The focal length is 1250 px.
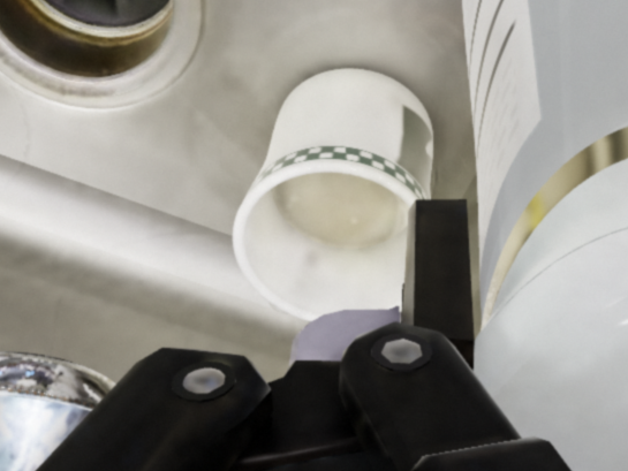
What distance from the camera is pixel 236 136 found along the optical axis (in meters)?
0.590

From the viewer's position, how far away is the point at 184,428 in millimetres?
109

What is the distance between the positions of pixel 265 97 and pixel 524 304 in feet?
1.479

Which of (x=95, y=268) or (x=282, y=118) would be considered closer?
(x=282, y=118)

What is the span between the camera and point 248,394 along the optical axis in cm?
11.3

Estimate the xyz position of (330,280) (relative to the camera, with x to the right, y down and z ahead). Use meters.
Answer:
(0.007, 0.020, 0.550)

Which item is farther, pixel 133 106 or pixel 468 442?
pixel 133 106

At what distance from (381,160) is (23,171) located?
202 mm

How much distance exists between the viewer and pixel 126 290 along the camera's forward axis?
24.32 inches

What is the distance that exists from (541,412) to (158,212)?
0.496 m

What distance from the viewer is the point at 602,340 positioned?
124 millimetres

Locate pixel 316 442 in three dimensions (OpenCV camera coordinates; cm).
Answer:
(0.0, 1.9, 11.6)

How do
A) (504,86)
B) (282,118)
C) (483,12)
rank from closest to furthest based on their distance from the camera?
1. (504,86)
2. (483,12)
3. (282,118)

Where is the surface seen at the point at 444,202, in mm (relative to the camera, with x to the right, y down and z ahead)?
(17, -4, 158)

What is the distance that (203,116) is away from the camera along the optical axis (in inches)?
23.08

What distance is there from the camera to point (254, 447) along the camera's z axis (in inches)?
4.53

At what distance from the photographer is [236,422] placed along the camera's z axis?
0.362 feet

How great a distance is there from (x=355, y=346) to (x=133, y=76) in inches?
18.76

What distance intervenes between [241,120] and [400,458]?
48.7 cm

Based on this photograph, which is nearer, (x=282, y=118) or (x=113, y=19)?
(x=282, y=118)

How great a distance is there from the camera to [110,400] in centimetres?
11.2

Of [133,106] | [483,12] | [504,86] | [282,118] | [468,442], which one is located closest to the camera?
[468,442]

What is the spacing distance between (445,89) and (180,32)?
0.122 m
